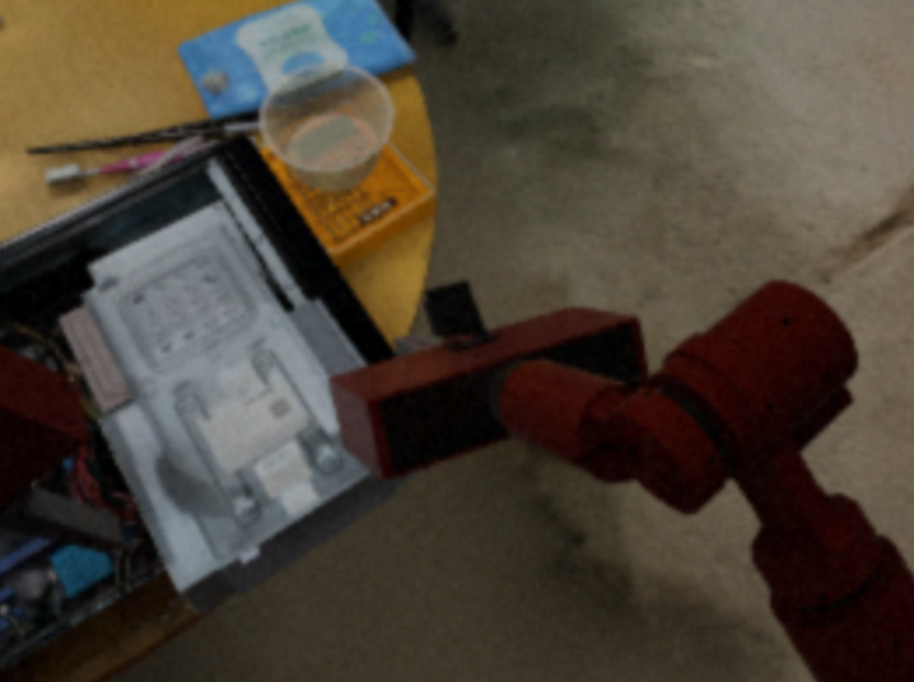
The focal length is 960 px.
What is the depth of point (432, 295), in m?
0.560
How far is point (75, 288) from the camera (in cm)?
80.3
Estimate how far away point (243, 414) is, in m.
0.635
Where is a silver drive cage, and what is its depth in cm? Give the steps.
Location: (218, 361)
Edges: (119, 468), (343, 329)
Span in pixels = sqrt((343 - 119)^2 + (468 - 329)^2) = 264 px
True span: about 17.1 cm
Depth = focal length * true span / span in pixels = 960 * 17.1 / 264 = 62.2 cm
